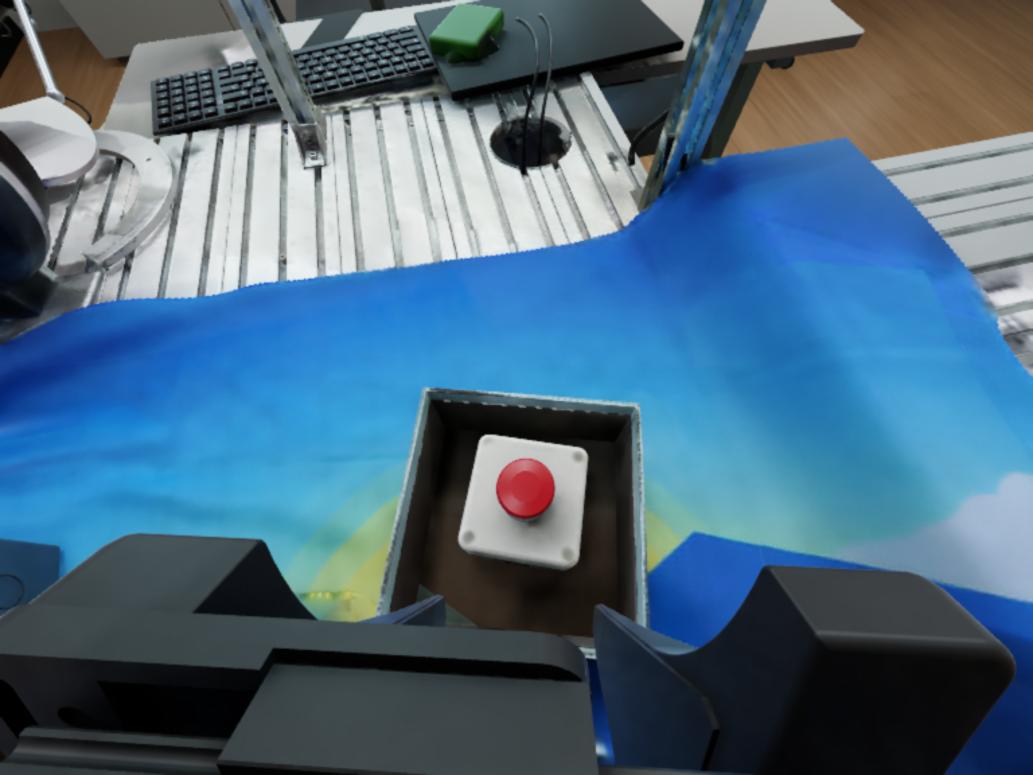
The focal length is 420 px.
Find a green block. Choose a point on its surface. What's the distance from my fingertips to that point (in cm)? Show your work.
Where the fingertips would meet: pixel (519, 610), depth ~ 15.0 cm
Green block: pixel (471, 41), depth ~ 55.9 cm
Forward = object depth - fingertip depth = 55.9 - 15.0 = 40.9 cm
Right of the fingertips ~ -6.1 cm
Down from the fingertips ~ -54.2 cm
Total distance = sqrt(forward**2 + right**2 + down**2) = sqrt(40.9**2 + (-6.1)**2 + (-54.2)**2) = 68.2 cm
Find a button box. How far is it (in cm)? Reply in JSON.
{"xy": [507, 474], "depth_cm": 23.3}
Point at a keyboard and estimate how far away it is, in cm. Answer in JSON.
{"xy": [346, 70], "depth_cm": 58.4}
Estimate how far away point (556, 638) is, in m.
0.040
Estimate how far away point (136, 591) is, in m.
0.045
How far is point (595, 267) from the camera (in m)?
0.428
